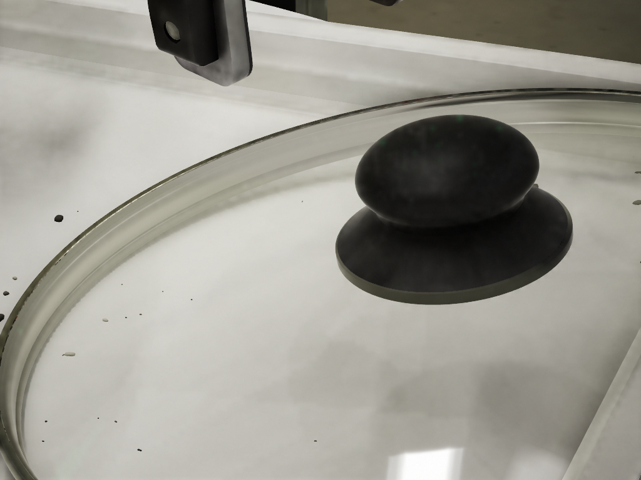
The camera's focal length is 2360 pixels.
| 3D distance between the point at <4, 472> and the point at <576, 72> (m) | 0.227 |
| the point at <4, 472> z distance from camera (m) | 0.589 |
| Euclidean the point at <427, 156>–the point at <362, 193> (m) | 0.019 |
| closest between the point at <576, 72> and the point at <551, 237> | point at <551, 237> |
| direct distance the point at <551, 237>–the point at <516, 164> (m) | 0.022 |
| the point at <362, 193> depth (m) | 0.576 |
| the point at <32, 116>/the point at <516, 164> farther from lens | point at <32, 116> |
